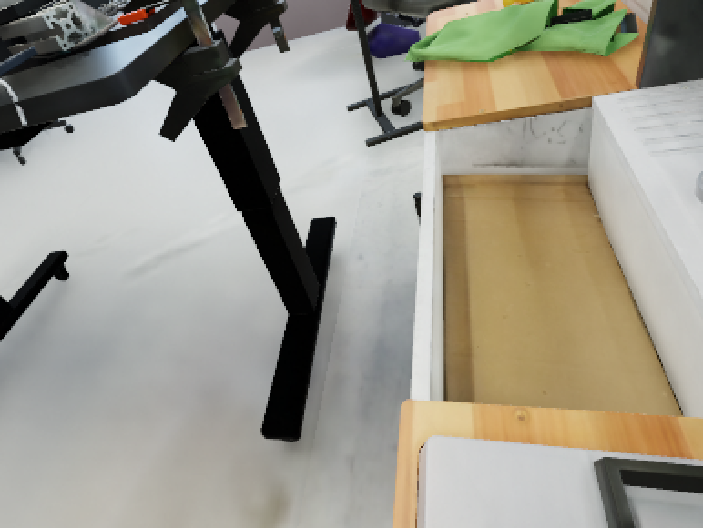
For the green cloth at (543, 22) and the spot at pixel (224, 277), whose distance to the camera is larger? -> the spot at pixel (224, 277)
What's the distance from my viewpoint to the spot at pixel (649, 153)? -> 0.381 metres
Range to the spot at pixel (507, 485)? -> 0.222 metres
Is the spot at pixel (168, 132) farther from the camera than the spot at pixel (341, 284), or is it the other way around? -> the spot at pixel (341, 284)
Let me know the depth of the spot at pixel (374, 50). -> 2.168 metres
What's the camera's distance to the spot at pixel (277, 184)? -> 0.805 metres
